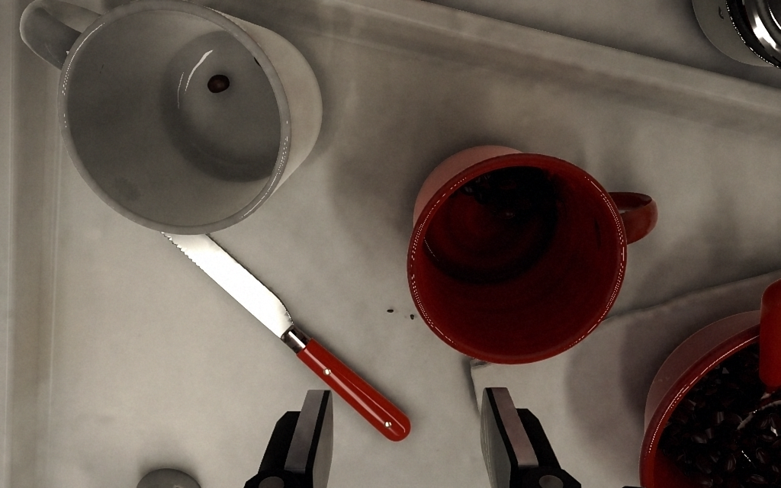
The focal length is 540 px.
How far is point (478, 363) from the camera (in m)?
0.321
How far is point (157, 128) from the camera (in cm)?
25.7
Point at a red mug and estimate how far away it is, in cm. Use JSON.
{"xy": [466, 271], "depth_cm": 30.7}
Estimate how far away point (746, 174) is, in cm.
29.2
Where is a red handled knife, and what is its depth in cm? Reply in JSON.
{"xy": [195, 245], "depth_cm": 30.0}
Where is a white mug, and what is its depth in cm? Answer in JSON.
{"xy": [151, 91], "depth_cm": 25.0}
